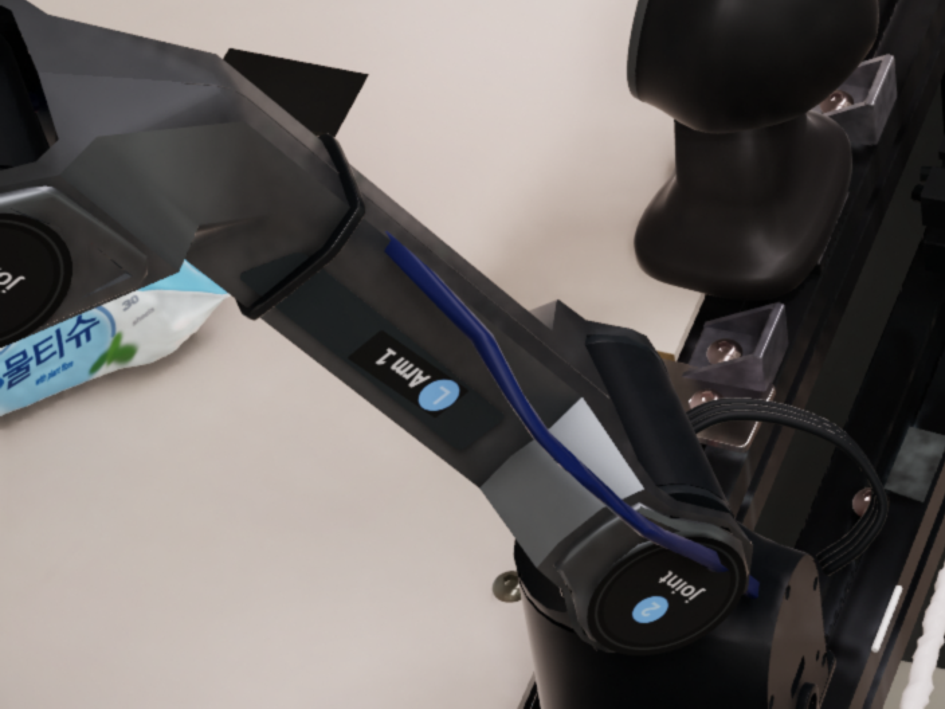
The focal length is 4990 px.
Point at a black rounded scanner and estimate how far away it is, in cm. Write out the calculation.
Pixel: (755, 54)
Edges: (627, 62), (830, 94)
Size in pixels = √((830 - 627)² + (94 - 62)²) = 206 px
True size ≈ 7.4 cm
Depth = focal length · true size / size in pixels = 4990 · 7.4 / 206 = 179.3 cm
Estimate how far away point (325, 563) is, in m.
1.757
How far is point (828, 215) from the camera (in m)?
1.844
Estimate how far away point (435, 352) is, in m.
1.503
